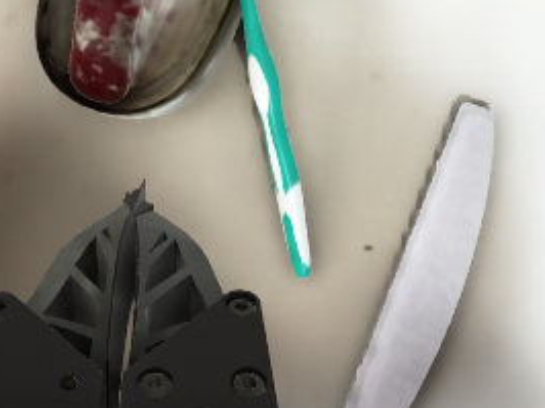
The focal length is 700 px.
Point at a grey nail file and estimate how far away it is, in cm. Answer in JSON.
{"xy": [462, 160], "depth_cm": 31.5}
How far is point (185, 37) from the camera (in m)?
0.306
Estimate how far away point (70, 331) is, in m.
0.135
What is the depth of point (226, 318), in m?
0.126
